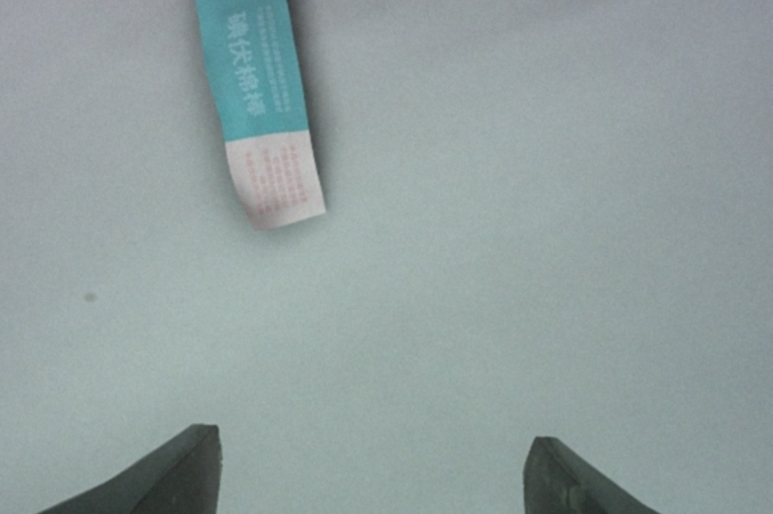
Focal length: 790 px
Gripper aimed at the surface at 240,193, within 2cm? No
For the next grasp on the surface at 125,445, shift left or shift right? Going by the photo, left.
If the end effector travels 4.1cm straight along where it's pointed, does it stop short of the surface at 125,445? Yes
Is the surface at 371,262 within a radius of 7cm around the gripper fingertips? No
By how much should the gripper move forward to bring its tips level with the surface at 240,193? The surface at 240,193: 10cm.
